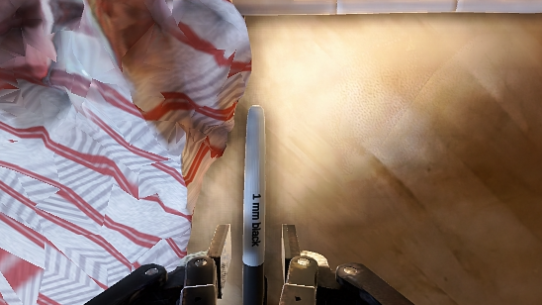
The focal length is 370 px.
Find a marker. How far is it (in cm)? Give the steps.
Position in the image: (254, 178)
Endpoints: (254, 104), (254, 266)
Size in pixels = 266 - 104 = 162 px
True size ≈ 8.8 cm
Distance = focal length × true size / size in pixels = 370 × 8.8 / 162 = 20.1 cm
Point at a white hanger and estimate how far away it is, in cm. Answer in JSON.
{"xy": [528, 5], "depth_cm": 17.0}
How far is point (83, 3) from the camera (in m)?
0.140
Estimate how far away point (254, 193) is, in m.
0.191
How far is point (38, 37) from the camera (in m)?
0.147
